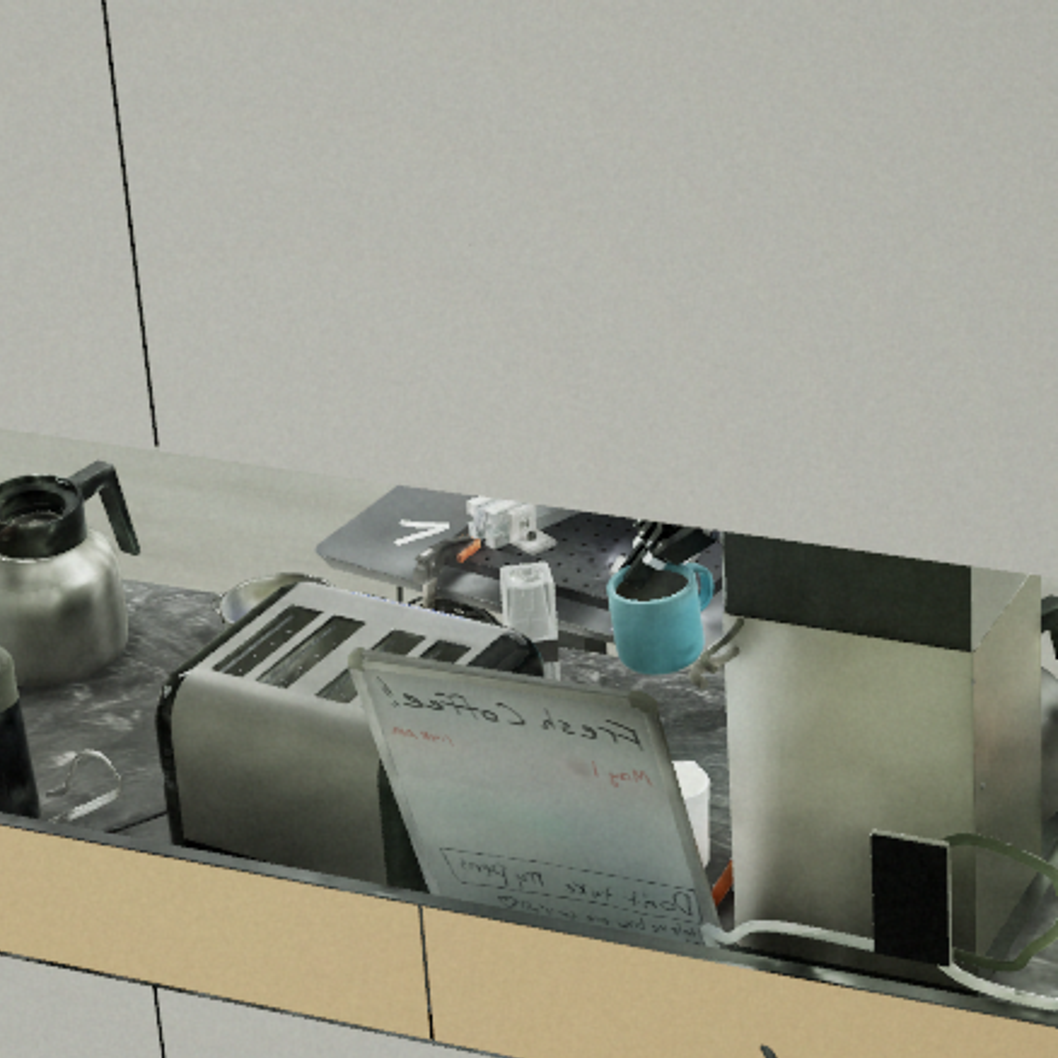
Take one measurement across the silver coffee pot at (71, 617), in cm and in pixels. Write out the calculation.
Real size ~ 21.5 cm
Edges: (28, 473), (71, 680)
Apparent size = sqrt((71 - 28)**2 + (680 - 473)**2) = 211 px
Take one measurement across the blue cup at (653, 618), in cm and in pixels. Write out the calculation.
Real size ~ 8.3 cm
Edges: (613, 624), (700, 613)
Apparent size = sqrt((700 - 613)**2 + (624 - 613)**2) = 88 px
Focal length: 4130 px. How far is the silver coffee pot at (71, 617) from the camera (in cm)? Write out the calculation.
Distance from the camera = focal length * real size / apparent size = 4130 * 21.5 / 211 = 420.8 cm
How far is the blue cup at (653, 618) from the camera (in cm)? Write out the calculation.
Distance from the camera = focal length * real size / apparent size = 4130 * 8.3 / 88 = 389.5 cm
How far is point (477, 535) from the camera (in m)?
4.511
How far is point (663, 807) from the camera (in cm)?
339.6
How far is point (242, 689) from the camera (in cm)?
368.2
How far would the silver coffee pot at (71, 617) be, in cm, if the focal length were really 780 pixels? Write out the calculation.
Distance from the camera = focal length * real size / apparent size = 780 * 21.5 / 211 = 79.5 cm
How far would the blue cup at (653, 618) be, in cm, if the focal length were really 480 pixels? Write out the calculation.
Distance from the camera = focal length * real size / apparent size = 480 * 8.3 / 88 = 45.3 cm
